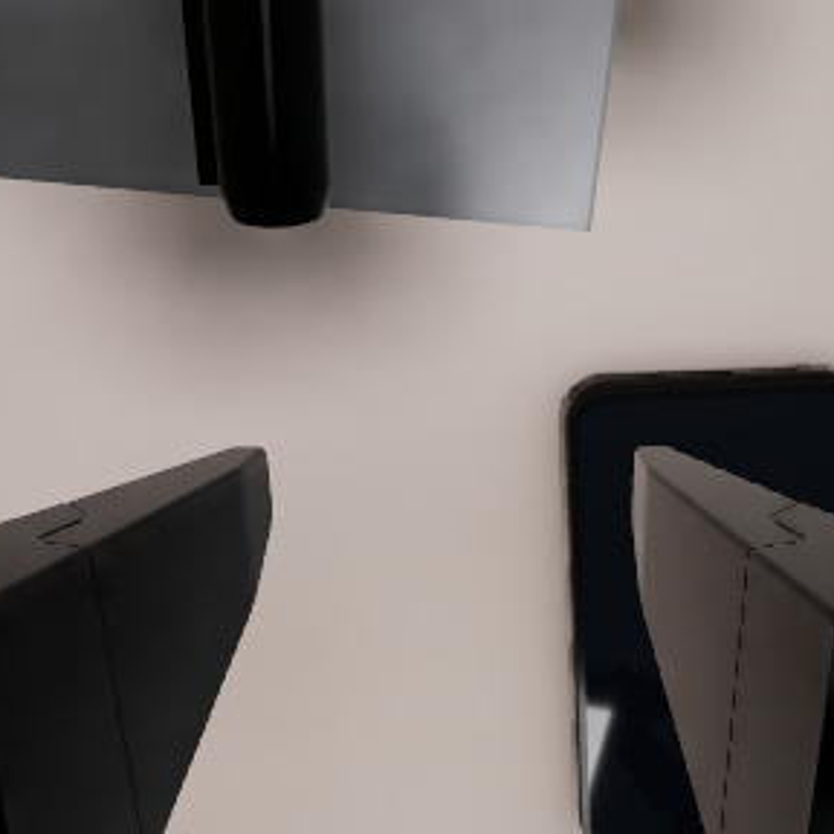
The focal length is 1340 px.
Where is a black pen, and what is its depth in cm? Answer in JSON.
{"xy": [250, 59], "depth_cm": 11.7}
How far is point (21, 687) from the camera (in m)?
0.101
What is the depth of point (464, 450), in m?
0.336
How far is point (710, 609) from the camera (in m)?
0.125
